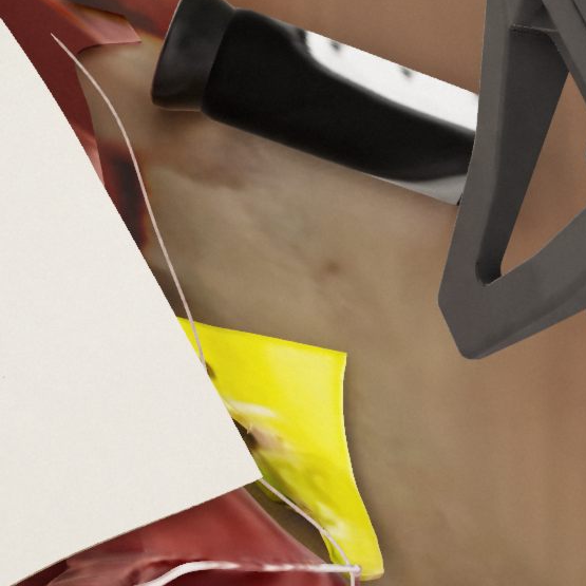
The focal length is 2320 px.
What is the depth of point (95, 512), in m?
0.395
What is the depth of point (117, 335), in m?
0.407
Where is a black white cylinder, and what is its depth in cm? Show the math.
Location: (203, 69)
Endpoints: (302, 151), (338, 42)
Size in pixels = sqrt((338 - 302)^2 + (151 - 42)^2) = 115 px
Actual size ≈ 2.5 cm
Depth = focal length * actual size / size in pixels = 2320 * 2.5 / 115 = 50.4 cm
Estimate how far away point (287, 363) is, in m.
0.487
